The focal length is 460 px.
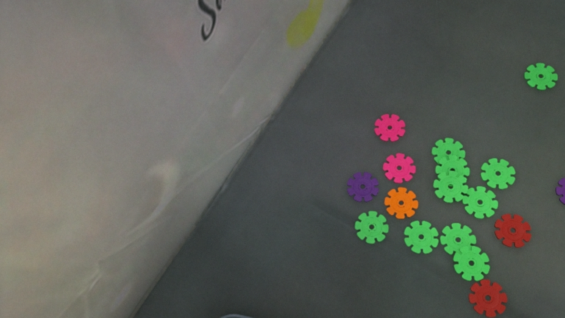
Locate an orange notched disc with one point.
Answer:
(395, 207)

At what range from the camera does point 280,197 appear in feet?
1.585

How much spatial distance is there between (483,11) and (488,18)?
0.037 feet

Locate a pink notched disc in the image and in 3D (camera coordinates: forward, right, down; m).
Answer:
(388, 121), at (0.496, 0.113, -0.040)

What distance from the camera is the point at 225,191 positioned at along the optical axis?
49.5 centimetres

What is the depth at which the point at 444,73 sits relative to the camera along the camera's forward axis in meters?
0.510

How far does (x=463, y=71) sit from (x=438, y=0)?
10.0 centimetres

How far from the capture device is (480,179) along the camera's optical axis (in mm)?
460

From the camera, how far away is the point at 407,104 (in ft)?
1.648

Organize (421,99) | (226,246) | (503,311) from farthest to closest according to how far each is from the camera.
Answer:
(421,99) > (226,246) > (503,311)

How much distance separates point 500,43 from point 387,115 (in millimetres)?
153

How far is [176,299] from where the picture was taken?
0.459 metres

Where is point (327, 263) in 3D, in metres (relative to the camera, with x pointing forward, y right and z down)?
(0.451, 0.043, 0.102)

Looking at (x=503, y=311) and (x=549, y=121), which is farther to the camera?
(x=549, y=121)

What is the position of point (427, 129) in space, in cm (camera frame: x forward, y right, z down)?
(48.8, 15.2, -3.1)

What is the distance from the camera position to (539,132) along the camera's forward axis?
47.0cm

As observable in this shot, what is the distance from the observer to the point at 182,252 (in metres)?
0.476

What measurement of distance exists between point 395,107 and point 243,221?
203mm

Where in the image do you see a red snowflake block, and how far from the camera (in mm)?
(521,228), 435 mm

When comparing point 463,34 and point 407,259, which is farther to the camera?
point 463,34

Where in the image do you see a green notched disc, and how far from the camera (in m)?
(481, 207), 0.448 m
